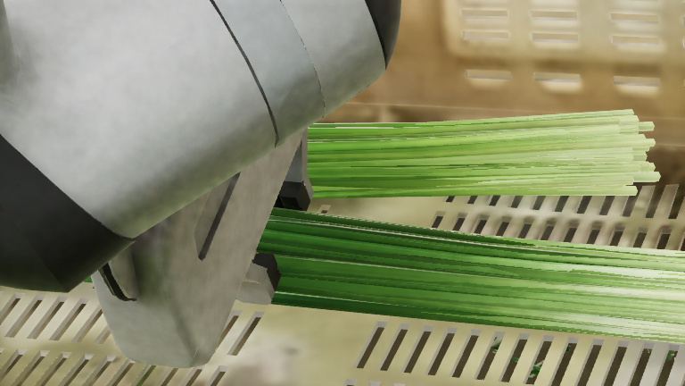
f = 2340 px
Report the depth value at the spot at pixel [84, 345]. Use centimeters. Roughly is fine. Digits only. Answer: 104
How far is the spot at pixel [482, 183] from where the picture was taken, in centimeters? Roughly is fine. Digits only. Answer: 111
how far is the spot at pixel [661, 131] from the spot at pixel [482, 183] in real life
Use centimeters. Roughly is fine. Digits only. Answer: 10
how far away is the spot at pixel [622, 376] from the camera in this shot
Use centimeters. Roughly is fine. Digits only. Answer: 98
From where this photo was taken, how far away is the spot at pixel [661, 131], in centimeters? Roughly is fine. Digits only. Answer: 115
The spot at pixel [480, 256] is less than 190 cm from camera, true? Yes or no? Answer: Yes.
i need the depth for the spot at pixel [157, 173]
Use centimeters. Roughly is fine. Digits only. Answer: 75
